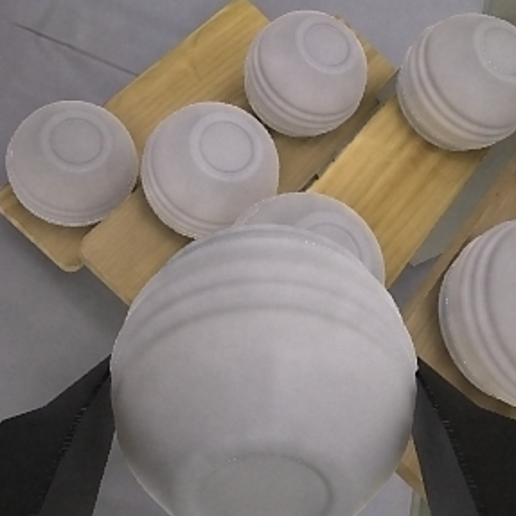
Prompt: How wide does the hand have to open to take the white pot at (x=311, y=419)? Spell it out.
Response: five centimetres

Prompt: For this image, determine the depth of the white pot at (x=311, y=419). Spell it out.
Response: ten centimetres

